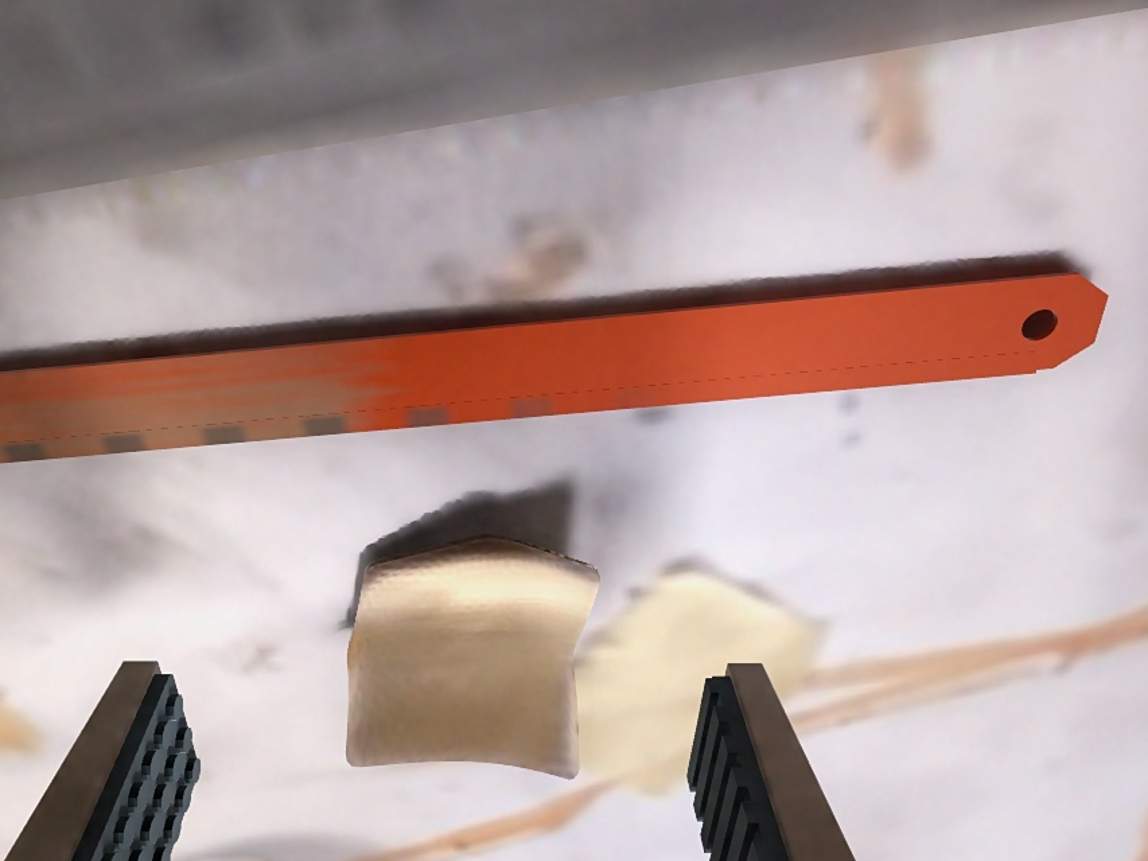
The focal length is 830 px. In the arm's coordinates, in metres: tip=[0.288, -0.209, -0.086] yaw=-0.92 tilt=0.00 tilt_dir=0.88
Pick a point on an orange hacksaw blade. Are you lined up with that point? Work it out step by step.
Orange hacksaw blade: at (841, 355)
Going straight down, the gripper lands at: (449, 621)
Offset right in the picture: about 0.048 m
Offset up in the picture: about 0.044 m
Picture right, in the arm's axes = (cos(yaw), sin(yaw)) = (cos(-0.92), sin(-0.92)) = (0.606, -0.796)
Picture up, in the arm's axes = (-sin(yaw), cos(yaw)) = (0.796, 0.606)
Move = offset right * picture right + offset up * picture up = 0.048 * (0.606, -0.796) + 0.044 * (0.796, 0.606) = (0.064, -0.012) m
New position = tip + move = (0.288, -0.209) + (0.064, -0.012) = (0.352, -0.221) m
Distance to move = sqrt(0.064^2 + (-0.012)^2) = 0.065 m
Lined up (within 0.02 m)? 0.065 >= 0.02, so no
